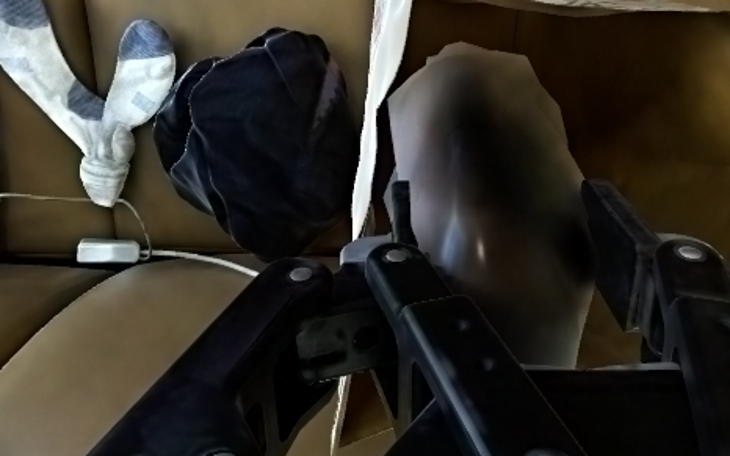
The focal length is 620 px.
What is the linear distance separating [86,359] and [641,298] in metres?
0.57

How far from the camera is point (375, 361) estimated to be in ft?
0.41

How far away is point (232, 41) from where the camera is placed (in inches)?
27.56

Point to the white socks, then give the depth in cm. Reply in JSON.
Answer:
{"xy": [7, 36], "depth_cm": 71.9}

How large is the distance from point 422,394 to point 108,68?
0.77 metres

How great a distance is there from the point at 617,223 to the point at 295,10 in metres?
0.60

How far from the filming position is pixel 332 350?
0.12 meters

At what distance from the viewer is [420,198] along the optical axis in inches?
5.44

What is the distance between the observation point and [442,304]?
102 mm

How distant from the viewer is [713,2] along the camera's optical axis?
42.8 centimetres

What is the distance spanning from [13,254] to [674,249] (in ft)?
3.08

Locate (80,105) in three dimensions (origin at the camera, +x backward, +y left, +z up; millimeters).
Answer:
(-757, 349, 154)

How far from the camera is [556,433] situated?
7.8 cm

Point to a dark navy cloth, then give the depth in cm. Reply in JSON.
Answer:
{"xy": [293, 146], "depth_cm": 62.3}

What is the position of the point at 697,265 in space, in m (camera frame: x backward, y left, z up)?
(-0.118, -0.062, -0.006)

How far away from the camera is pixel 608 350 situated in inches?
16.90
